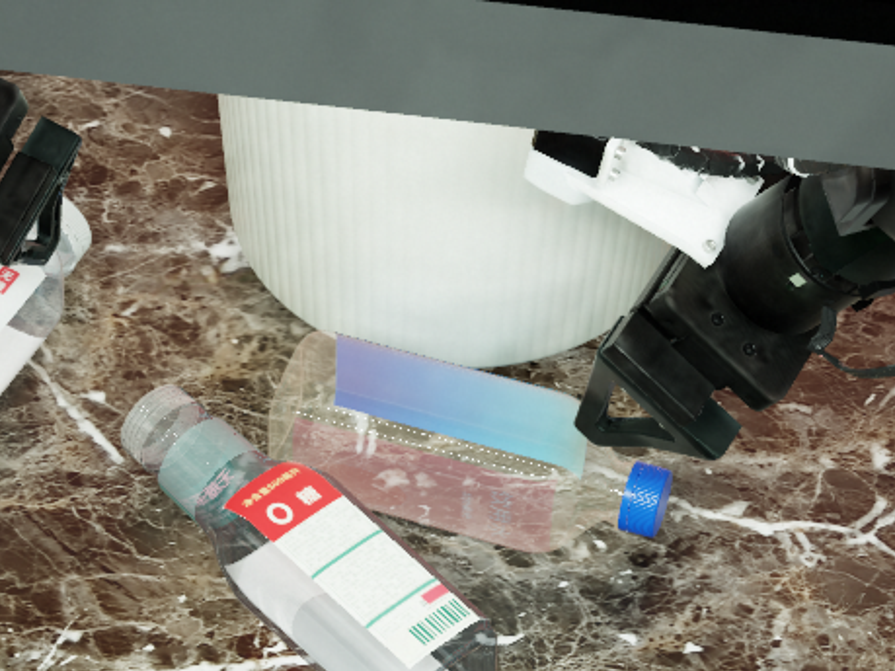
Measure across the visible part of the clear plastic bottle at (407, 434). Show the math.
Physical span ≈ 16.1 cm
Endpoints: (273, 398), (623, 494)
Span in the image = √((623 - 273)² + (494 - 398)²) = 363 px
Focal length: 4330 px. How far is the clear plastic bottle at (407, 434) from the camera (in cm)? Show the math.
Distance from the camera = focal length · physical span / span in the image = 4330 · 16.1 / 363 = 192.0 cm
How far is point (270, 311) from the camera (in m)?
2.03
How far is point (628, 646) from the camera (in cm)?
190.5
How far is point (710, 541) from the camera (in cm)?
194.4
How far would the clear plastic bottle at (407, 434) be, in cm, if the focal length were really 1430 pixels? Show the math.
Distance from the camera = focal length · physical span / span in the image = 1430 · 16.1 / 363 = 63.4 cm
